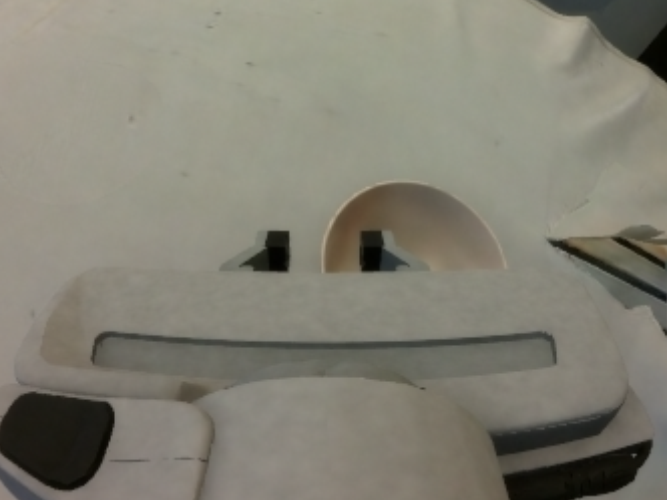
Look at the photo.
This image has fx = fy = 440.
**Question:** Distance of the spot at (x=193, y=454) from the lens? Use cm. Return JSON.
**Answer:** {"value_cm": 7.0}

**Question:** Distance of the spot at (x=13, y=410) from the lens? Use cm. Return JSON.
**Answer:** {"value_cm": 7.9}

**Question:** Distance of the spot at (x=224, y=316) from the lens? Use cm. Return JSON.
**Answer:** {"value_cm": 13.7}

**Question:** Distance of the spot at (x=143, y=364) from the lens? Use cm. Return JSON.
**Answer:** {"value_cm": 12.0}

